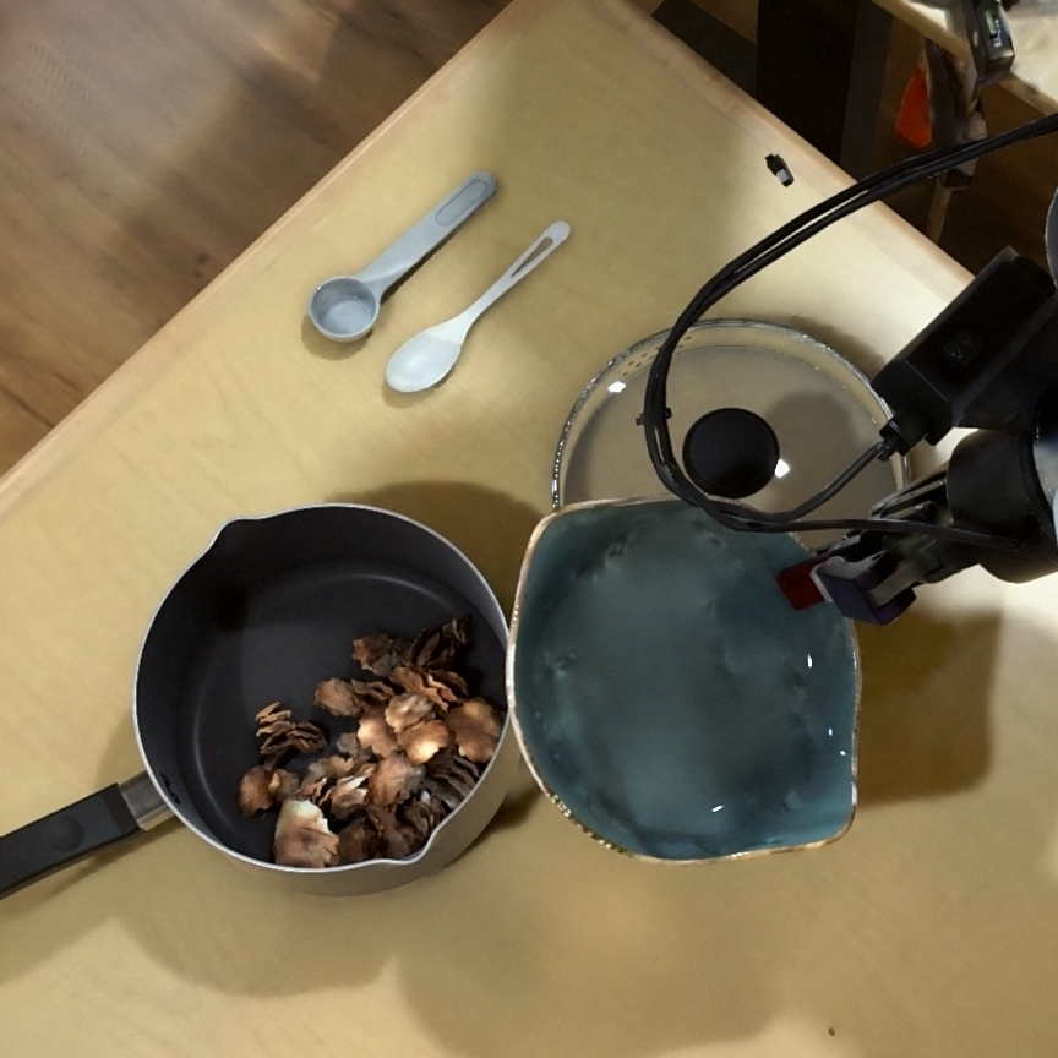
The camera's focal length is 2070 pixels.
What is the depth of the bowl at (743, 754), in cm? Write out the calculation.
Physical size ≈ 18.2 cm
Opposite edges: (506, 680), (861, 680)
Size in the image = 861 − 506 = 355 px
Distance from the camera = focal length × physical size ÷ size in the image = 2070 × 18.2 ÷ 355 = 106.1 cm
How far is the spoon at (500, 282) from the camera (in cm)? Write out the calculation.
Physical size ≈ 15.0 cm
Opposite edges: (394, 389), (561, 221)
Size in the image = √((561 − 394)² + (389 − 221)²) = 237 px
Distance from the camera = focal length × physical size ÷ size in the image = 2070 × 15.0 ÷ 237 = 131.0 cm
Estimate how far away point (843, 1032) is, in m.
1.131
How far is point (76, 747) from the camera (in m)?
1.194
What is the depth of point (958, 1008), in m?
1.132
